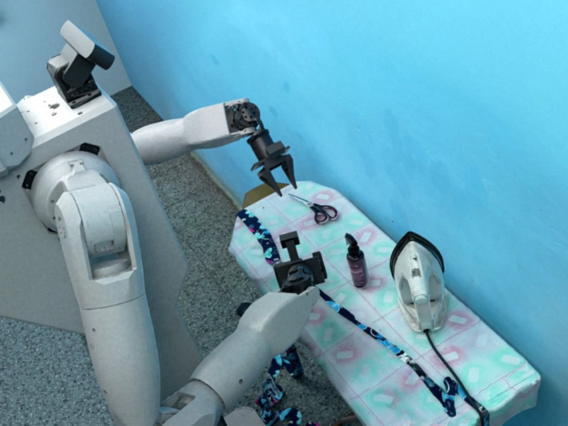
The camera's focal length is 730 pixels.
the scissors seen at 318,209 ↔ the point at 358,40 distance (feet)	2
the purple spray bottle seen at 355,267 distance to camera (feet)	6
measured distance the point at 12,350 to the navy blue floral ribbon seen at 451,389 (feet)	8
